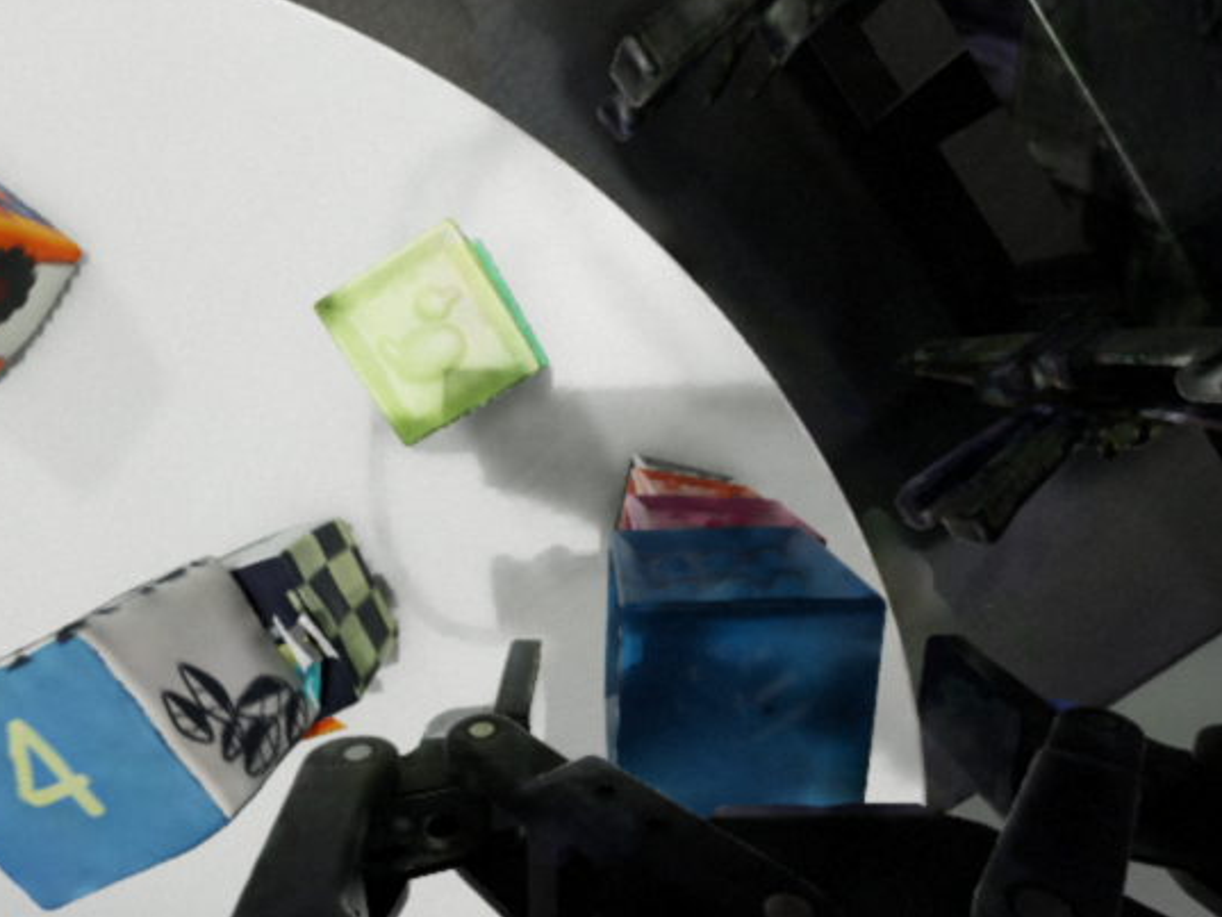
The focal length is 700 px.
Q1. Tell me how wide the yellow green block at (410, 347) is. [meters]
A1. Probably around 0.054 m.

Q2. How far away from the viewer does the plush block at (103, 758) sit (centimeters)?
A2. About 21.2 cm from the camera.

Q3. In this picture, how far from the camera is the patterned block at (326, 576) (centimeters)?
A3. Estimated at 31.2 cm.

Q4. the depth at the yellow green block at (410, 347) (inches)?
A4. 9.1 in from the camera.

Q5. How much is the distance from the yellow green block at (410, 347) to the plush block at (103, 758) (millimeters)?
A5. approx 159 mm

